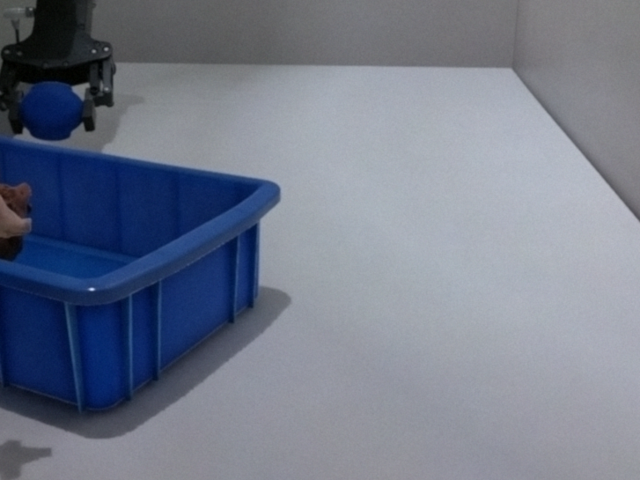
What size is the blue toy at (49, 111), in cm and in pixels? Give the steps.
True size ~ 4.8 cm
Edges: (19, 111), (81, 111)
Apparent size = 81 - 19 = 62 px
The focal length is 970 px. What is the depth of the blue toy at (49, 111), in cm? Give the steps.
Distance = focal length * true size / apparent size = 970 * 4.8 / 62 = 75.1 cm
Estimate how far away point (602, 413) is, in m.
0.48
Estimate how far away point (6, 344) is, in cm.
48.5
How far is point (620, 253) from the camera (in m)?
0.68
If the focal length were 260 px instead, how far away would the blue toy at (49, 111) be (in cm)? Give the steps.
Distance = focal length * true size / apparent size = 260 * 4.8 / 62 = 20.1 cm
